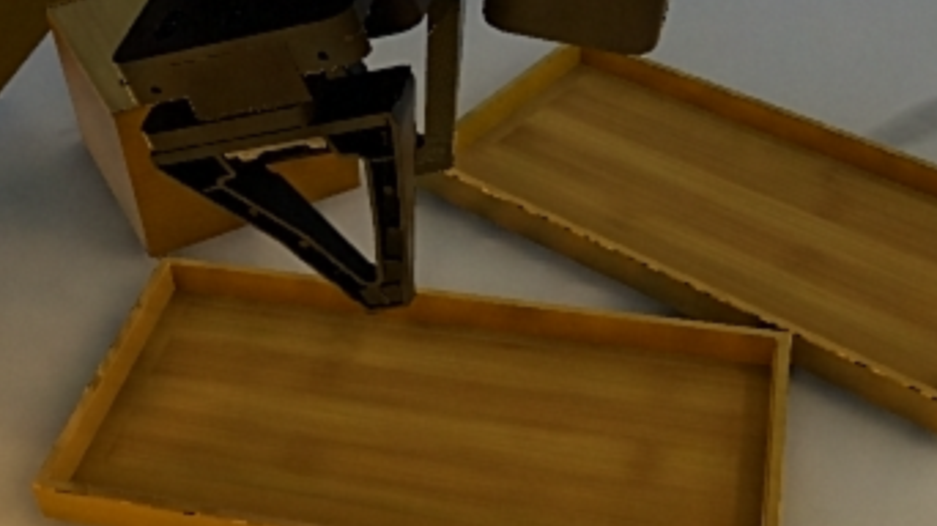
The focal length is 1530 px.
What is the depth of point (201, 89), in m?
0.36
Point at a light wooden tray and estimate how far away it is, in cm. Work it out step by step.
Location: (404, 467)
Endpoints: (96, 375), (782, 489)
Apparent span = sqrt((782 - 96)^2 + (489 - 375)^2) = 695 px
Physical span ≈ 28.1 cm
Distance from the camera = focal length * physical span / apparent span = 1530 * 28.1 / 695 = 61.9 cm
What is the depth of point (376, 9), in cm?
37.9
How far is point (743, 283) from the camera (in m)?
0.68
